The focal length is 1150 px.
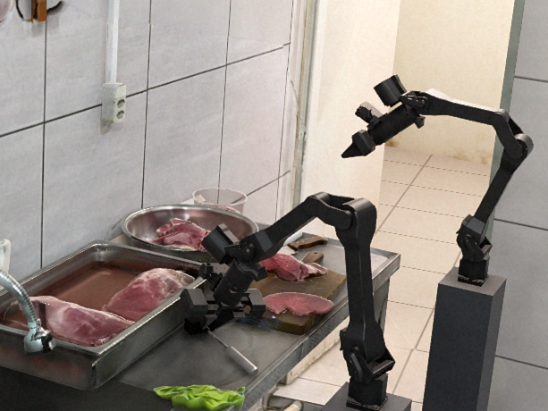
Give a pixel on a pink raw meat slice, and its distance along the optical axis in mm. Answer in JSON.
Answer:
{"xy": [281, 303], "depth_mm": 2599}

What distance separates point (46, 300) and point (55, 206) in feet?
1.00

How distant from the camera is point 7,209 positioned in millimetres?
2432

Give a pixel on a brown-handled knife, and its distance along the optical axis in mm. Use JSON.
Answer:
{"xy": [290, 247], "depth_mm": 3001}

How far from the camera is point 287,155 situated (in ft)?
12.37

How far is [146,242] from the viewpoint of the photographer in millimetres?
2703

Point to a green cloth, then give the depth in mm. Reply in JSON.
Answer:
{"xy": [207, 398], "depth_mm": 2162}

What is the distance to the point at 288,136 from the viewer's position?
375.0 centimetres

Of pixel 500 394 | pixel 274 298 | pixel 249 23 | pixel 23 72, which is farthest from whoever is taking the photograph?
pixel 500 394

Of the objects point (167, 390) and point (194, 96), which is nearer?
point (167, 390)

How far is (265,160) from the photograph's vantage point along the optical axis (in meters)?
3.64

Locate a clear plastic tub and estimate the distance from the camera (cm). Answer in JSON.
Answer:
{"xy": [207, 197], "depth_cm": 311.4}

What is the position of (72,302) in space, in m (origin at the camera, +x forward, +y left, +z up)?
(2.478, 0.432, -0.208)

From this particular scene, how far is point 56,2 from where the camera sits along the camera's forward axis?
244.7cm

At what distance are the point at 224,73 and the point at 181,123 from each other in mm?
257

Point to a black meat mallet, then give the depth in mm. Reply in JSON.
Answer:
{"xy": [194, 322], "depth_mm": 2470}

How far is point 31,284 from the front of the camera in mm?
2449

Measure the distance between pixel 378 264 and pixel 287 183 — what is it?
895mm

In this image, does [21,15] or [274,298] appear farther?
[274,298]

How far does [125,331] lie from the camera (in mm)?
2231

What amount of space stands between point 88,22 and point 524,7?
1369 millimetres

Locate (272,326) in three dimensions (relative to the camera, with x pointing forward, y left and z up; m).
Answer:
(2.532, 0.004, -0.266)
